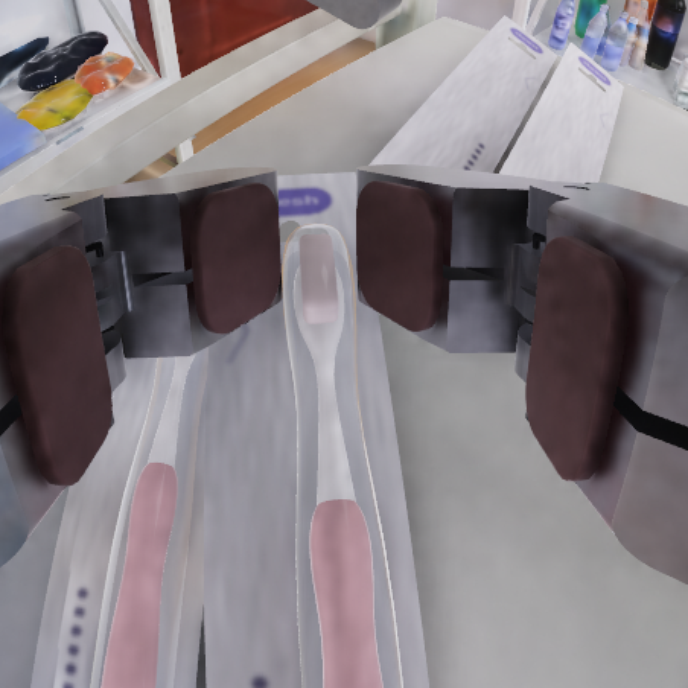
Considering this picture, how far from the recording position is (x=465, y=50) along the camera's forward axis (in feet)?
1.11

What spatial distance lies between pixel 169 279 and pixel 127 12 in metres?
1.90

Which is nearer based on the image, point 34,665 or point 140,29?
point 34,665

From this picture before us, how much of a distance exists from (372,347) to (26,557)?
4.67 inches

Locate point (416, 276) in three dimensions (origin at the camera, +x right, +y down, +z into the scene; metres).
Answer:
(0.014, -0.013, 0.111)

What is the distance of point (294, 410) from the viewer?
0.447ft

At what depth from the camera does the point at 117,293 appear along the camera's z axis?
10.1 cm

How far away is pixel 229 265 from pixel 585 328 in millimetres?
74

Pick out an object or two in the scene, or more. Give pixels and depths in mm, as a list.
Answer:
- toothbrush packet (496, 86): 282 mm

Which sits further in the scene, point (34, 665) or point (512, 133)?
point (512, 133)

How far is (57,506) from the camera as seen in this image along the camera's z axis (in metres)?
0.15

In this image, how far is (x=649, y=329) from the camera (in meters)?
0.05

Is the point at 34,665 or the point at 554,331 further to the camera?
the point at 34,665

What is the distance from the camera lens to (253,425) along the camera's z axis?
0.13m

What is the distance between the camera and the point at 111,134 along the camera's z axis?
240mm

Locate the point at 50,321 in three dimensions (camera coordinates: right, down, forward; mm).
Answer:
(-35, -2, 62)

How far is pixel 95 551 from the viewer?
144 millimetres
